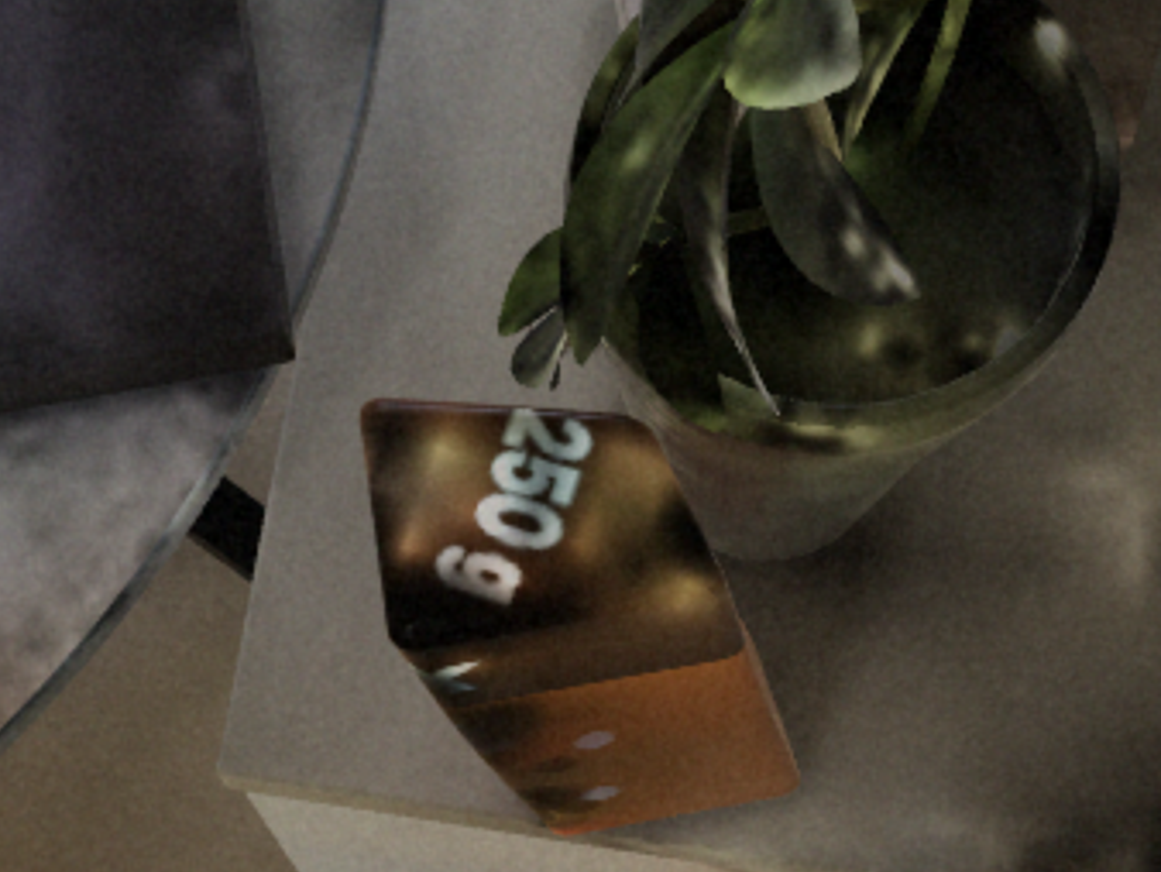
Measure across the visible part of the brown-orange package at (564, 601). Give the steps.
Actual size ≈ 10.5 cm
Edges: (405, 658), (710, 550)
Size in pixels = √((710 - 405)² + (658 - 550)²) = 324 px
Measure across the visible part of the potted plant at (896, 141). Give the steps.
Actual size ≈ 17.6 cm
Edges: (623, 31), (1112, 229)
Size in pixels = √((1112 - 623)² + (229 - 31)²) = 528 px
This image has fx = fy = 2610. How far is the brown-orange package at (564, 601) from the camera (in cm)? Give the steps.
Distance from the camera = focal length × actual size / size in pixels = 2610 × 10.5 / 324 = 84.6 cm
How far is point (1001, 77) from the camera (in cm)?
90.8
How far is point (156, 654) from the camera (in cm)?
176.4
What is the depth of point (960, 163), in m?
0.899
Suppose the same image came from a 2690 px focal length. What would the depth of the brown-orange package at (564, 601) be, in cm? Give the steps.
Distance from the camera = focal length × actual size / size in pixels = 2690 × 10.5 / 324 = 87.2 cm
